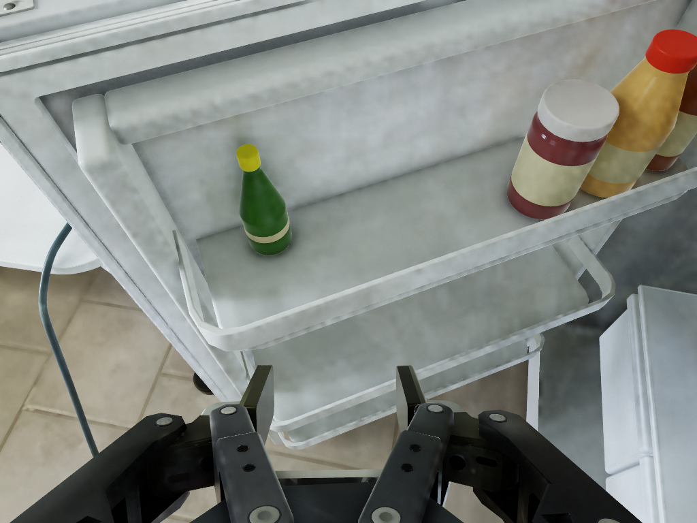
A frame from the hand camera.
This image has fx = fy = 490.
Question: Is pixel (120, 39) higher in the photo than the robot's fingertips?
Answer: Yes.

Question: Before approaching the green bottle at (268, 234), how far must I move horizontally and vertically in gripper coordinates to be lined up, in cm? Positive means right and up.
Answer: (-7.0, +2.5)

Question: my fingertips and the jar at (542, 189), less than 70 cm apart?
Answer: Yes.

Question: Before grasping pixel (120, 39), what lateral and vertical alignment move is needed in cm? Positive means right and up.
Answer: (-13.7, +16.6)

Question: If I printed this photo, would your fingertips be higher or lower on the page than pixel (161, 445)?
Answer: Higher.

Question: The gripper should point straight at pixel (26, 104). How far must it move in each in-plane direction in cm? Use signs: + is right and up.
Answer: (-20.5, +12.8)

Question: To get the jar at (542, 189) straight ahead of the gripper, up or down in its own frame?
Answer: up

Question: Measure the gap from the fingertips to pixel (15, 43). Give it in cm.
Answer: 28.4

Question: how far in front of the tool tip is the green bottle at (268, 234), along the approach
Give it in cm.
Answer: 26.5

